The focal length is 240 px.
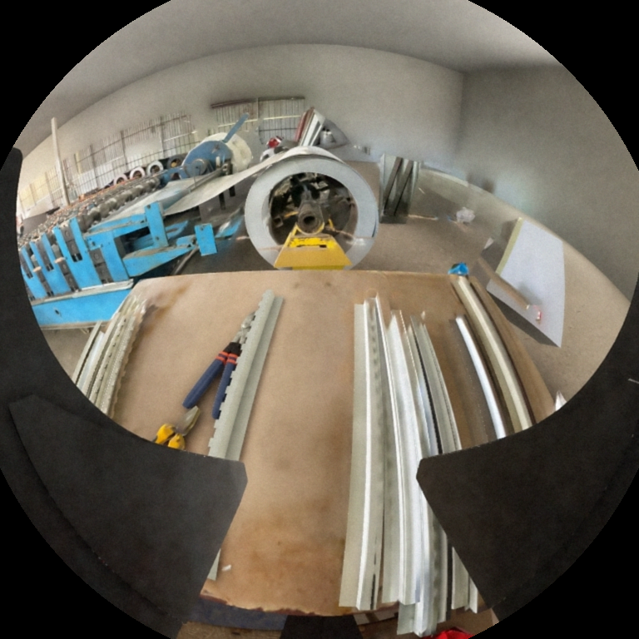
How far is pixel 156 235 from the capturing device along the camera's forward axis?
1014 mm

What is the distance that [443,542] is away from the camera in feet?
0.61

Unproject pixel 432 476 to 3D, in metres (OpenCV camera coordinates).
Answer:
(0.043, 0.059, 0.072)

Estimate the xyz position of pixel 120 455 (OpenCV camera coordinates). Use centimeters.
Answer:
(-3.4, 2.3, 2.6)

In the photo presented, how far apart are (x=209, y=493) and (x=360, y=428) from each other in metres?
0.32

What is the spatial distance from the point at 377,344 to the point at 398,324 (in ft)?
0.22

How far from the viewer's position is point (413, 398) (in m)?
0.35

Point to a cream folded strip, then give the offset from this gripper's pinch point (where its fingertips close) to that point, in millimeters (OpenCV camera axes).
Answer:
[473,306], offset (393, -98, 454)

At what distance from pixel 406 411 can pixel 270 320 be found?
32.1 cm

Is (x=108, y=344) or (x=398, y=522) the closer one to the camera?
(x=398, y=522)

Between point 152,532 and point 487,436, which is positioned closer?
point 152,532

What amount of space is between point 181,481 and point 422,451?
0.33 metres

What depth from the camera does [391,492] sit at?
0.869 ft

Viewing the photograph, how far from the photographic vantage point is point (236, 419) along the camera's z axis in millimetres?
343

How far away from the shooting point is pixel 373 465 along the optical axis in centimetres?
28.2

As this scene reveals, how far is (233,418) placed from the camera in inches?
13.39

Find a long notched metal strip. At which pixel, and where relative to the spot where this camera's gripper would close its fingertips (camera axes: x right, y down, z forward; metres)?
[227, 424], offset (-0.143, 0.093, 0.236)

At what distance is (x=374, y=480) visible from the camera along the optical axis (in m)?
0.27

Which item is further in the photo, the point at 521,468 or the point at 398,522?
the point at 398,522
